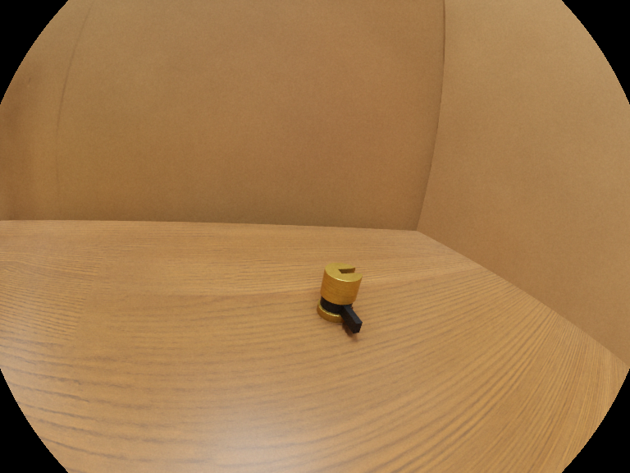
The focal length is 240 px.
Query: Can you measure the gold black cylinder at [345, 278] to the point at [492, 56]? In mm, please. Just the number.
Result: 482
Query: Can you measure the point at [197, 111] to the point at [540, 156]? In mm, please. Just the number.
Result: 507
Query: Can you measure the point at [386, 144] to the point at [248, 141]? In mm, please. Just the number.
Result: 240
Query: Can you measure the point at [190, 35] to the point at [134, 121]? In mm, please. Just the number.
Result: 149
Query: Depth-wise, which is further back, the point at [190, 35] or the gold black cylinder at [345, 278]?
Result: point at [190, 35]
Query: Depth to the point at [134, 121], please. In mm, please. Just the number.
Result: 235
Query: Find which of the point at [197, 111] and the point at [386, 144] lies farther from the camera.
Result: point at [386, 144]
